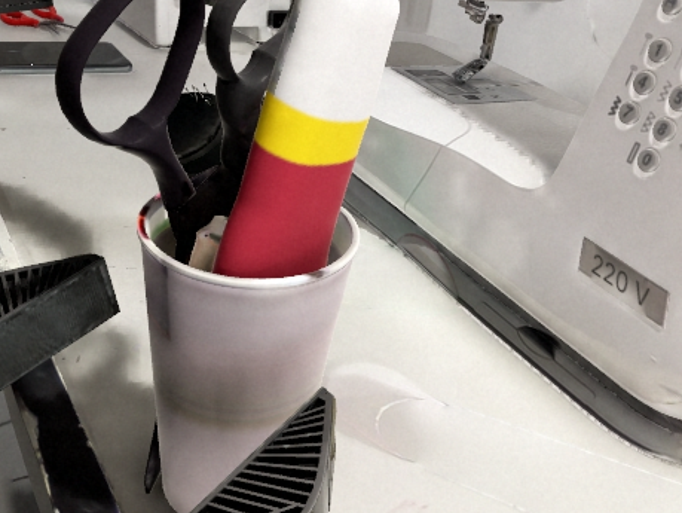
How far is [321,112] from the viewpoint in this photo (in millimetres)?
221

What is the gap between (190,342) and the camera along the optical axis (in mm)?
243

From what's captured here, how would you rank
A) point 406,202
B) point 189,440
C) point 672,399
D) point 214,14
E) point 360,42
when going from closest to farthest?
point 360,42 → point 214,14 → point 189,440 → point 672,399 → point 406,202

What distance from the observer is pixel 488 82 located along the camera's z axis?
583mm

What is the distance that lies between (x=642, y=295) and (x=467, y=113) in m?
0.203

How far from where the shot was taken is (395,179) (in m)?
0.489

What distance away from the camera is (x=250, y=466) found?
7.98 inches

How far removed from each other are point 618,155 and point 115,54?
55.3 cm

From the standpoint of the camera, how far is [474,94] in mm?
551

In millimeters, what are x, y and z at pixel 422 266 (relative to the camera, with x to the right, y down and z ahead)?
(53, 7, 487)

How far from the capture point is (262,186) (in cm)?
22.3

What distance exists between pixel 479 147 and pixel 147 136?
268mm

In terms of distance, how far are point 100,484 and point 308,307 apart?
0.377 ft

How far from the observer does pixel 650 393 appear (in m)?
0.357

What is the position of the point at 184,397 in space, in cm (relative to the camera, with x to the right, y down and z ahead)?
(-5.3, 4.8, 25.8)

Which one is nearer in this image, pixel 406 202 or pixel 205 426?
pixel 205 426

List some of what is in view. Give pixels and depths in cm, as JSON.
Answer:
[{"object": "red handled scissors", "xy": [54, 15], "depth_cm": 85.2}]

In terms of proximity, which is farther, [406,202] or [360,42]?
[406,202]
